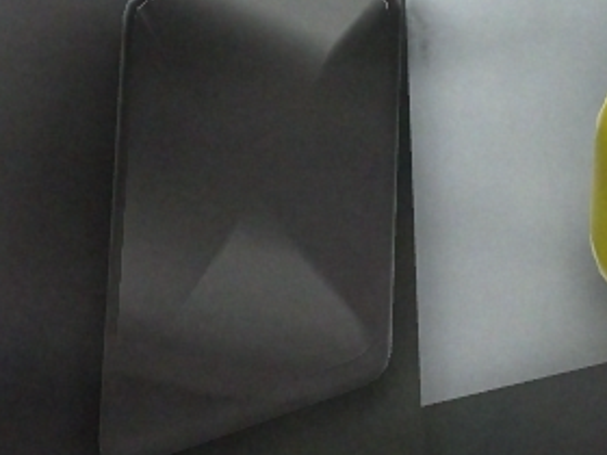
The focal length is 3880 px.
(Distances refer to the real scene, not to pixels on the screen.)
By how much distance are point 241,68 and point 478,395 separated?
8.5 cm

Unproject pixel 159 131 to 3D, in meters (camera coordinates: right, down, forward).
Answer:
(-0.030, -0.020, 0.803)

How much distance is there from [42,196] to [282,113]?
0.053 meters

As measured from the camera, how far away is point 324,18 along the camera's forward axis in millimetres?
814

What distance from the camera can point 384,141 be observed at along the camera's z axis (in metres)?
0.802

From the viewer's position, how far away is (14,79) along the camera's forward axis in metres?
0.819

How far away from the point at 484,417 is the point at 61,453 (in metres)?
0.086

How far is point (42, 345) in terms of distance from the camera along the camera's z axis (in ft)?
2.608

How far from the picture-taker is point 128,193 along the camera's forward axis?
2.617ft

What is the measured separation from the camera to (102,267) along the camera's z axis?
2.631 feet

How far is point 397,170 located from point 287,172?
0.026 meters

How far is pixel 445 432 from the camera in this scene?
31.07 inches

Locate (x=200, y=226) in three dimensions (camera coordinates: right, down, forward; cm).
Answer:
(-2.1, 0.0, 79.5)

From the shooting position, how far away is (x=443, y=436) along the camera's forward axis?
31.05 inches

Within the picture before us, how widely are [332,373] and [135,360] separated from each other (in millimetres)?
40

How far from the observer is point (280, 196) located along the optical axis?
0.797 metres

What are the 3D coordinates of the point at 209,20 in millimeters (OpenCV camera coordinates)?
(-20, -43, 814)
